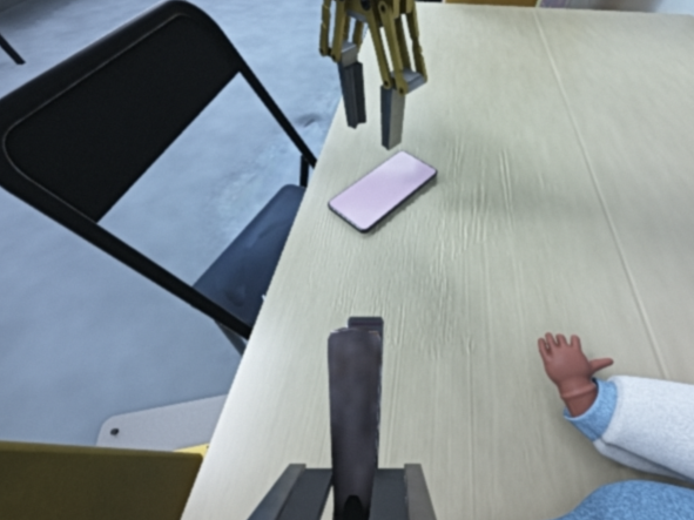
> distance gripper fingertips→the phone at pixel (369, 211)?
34.9 centimetres
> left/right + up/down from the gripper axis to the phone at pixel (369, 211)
2.3 centimetres left, then 16.5 centimetres up
